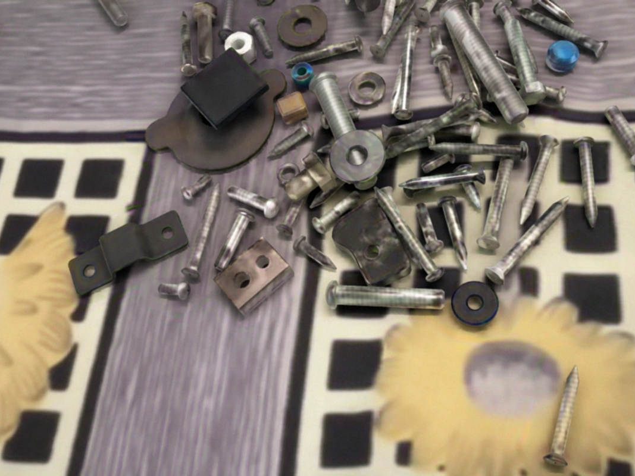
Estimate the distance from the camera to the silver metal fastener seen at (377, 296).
Roughly 7.9 inches.
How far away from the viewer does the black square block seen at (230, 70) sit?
Roughly 8.8 inches.
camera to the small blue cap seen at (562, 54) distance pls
Roughly 8.7 inches.
